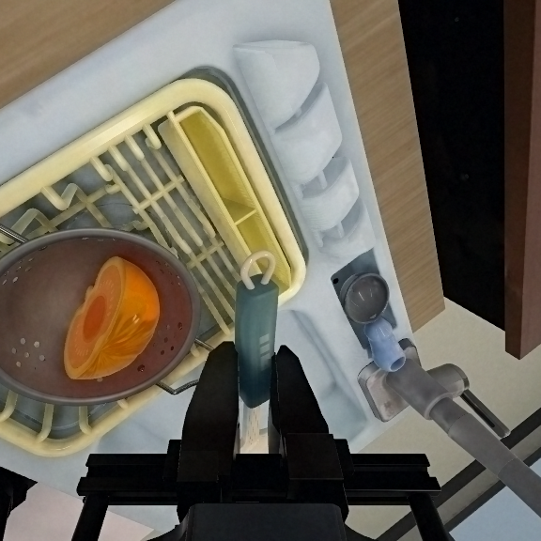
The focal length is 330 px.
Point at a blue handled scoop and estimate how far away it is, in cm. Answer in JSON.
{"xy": [365, 296], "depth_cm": 25.2}
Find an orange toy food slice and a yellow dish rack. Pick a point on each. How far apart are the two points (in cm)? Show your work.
Orange toy food slice: at (123, 311), depth: about 14.4 cm
Yellow dish rack: at (209, 155), depth: about 17.1 cm
Offset in the image plane: about 8.5 cm
Depth offset = 17.1 - 14.4 = 2.7 cm
Distance = sqrt(offset in the image plane^2 + depth offset^2) = sqrt(8.5^2 + 2.7^2) = 8.9 cm
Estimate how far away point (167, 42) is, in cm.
12.9
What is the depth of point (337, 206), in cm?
17.2
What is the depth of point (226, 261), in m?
0.221
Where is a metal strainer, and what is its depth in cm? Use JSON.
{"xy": [48, 284], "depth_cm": 16.8}
